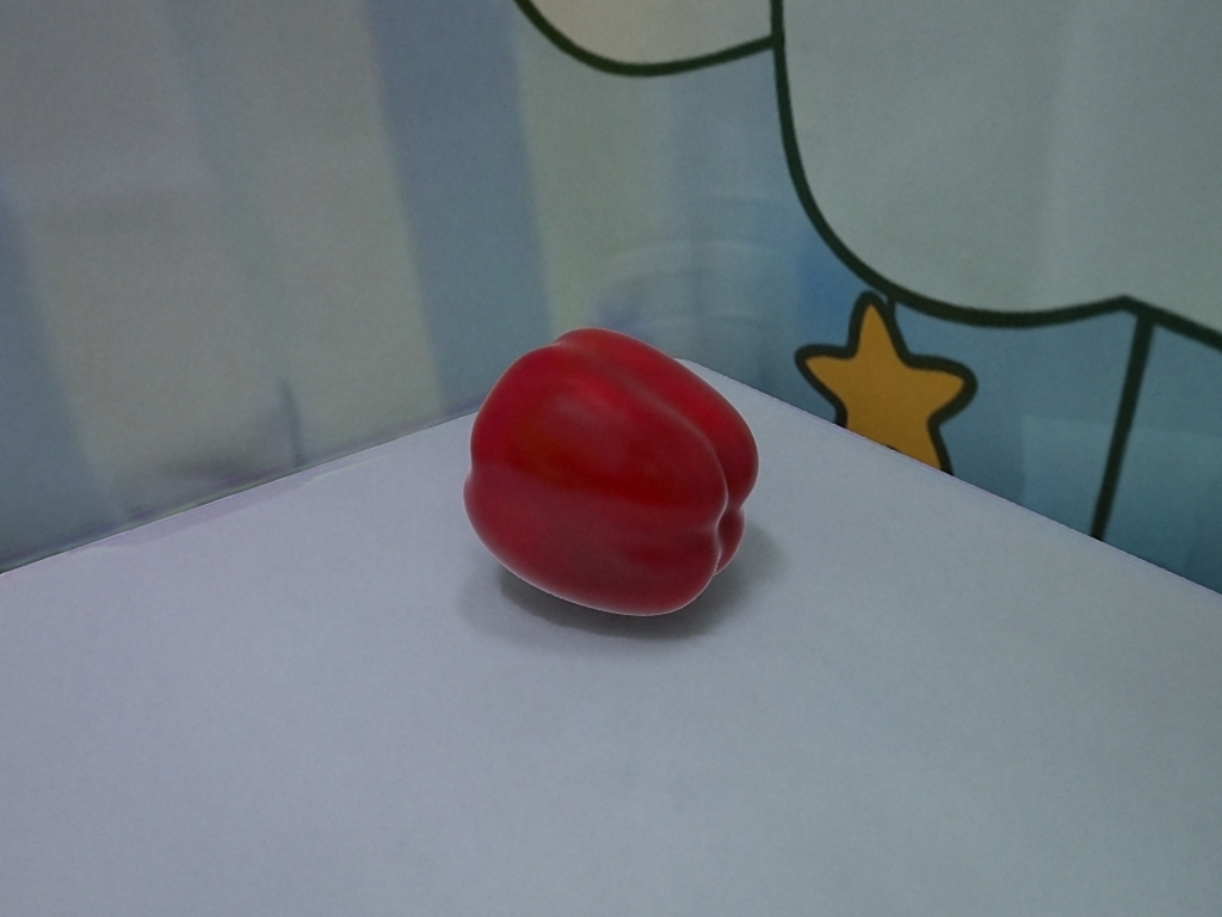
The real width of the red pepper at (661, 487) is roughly 8.7 cm.
